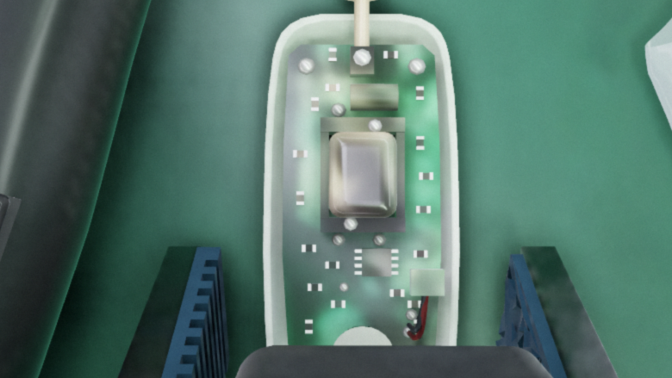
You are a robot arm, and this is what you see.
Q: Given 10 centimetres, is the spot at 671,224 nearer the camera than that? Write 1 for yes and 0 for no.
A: 0
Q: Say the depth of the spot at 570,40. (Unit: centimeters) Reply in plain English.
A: The camera is 16.2 centimetres from the spot at 570,40.
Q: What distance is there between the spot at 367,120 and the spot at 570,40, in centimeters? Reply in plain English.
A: Straight line: 4.6 centimetres.
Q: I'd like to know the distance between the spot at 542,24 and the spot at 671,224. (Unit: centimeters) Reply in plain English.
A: Estimated: 4.6 centimetres.
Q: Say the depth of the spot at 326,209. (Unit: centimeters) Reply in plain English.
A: Roughly 14.7 centimetres.
